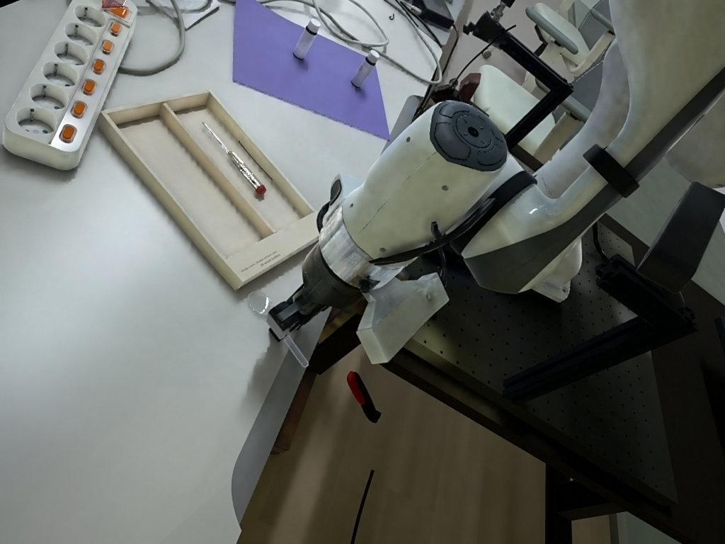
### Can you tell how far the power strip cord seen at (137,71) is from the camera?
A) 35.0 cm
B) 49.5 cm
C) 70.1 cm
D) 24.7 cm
C

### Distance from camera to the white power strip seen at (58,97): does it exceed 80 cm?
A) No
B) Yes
A

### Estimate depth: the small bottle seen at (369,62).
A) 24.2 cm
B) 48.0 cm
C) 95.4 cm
C

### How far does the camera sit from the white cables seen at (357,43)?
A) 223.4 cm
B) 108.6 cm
B

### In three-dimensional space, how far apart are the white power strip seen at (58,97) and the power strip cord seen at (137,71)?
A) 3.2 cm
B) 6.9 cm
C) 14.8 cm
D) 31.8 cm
C

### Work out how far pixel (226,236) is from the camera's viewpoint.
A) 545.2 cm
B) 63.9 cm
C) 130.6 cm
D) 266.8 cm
B

